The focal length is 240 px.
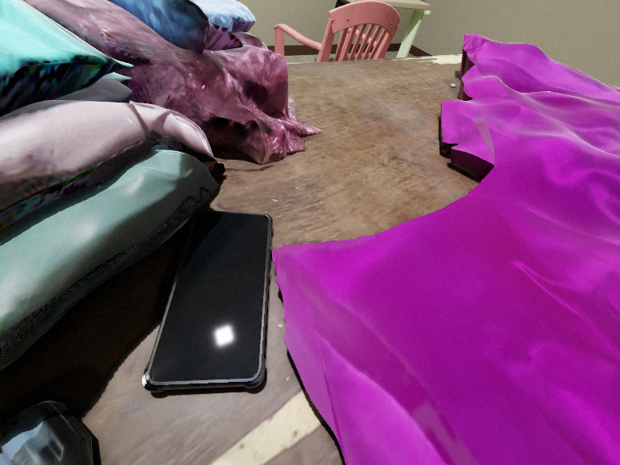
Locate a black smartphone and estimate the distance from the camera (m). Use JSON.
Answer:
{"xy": [221, 298], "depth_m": 0.206}

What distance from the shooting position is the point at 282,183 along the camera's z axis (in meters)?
0.326

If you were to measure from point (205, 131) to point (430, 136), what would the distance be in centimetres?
41.6

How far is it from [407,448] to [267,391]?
103mm

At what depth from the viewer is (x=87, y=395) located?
6.52 inches

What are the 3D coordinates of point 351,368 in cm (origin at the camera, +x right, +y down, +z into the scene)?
(3.2, 10.4, 18.5)

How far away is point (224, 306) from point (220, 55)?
0.273 metres

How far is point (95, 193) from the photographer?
15.3cm

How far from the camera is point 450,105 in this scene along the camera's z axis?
511mm

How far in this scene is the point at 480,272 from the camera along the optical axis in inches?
10.50

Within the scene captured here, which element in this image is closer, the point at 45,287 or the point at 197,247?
the point at 45,287

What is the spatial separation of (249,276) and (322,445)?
13.7cm

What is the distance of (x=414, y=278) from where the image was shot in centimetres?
25.0

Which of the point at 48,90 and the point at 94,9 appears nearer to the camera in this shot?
the point at 48,90

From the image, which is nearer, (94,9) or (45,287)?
(45,287)

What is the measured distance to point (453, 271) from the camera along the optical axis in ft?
0.859

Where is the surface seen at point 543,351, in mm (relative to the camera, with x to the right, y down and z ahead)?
(214, 109, 222)

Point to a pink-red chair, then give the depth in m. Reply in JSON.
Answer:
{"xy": [354, 10], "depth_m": 1.060}

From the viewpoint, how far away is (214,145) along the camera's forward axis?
315mm
